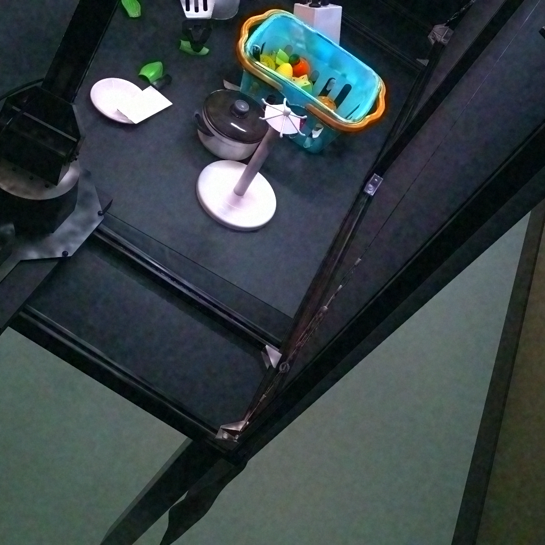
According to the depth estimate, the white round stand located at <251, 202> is 1.20 metres from the camera.
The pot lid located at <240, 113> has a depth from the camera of 1.21 metres.
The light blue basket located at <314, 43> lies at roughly 1.34 metres from the camera.
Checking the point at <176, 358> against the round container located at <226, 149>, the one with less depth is the point at <176, 358>.
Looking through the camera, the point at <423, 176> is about 0.96 metres away.
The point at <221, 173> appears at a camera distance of 1.21 metres.
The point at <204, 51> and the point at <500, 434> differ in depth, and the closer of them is the point at <204, 51>.
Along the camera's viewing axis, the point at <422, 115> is 1.21 metres out.
